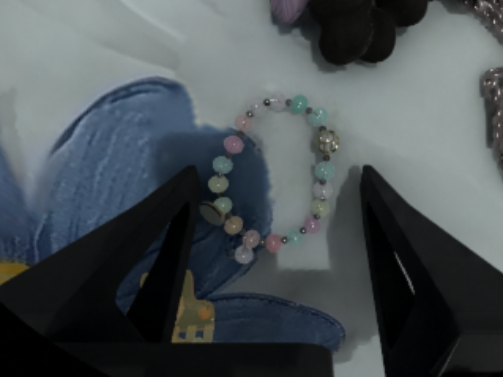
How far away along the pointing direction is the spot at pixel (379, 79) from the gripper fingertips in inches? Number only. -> 1.1
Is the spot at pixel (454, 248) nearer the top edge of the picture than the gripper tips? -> no
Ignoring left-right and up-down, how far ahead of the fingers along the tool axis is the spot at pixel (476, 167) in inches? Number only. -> 0.4
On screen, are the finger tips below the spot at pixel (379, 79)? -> yes
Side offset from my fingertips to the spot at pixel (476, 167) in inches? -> right by 3.5
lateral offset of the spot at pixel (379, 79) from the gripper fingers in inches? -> right by 1.7
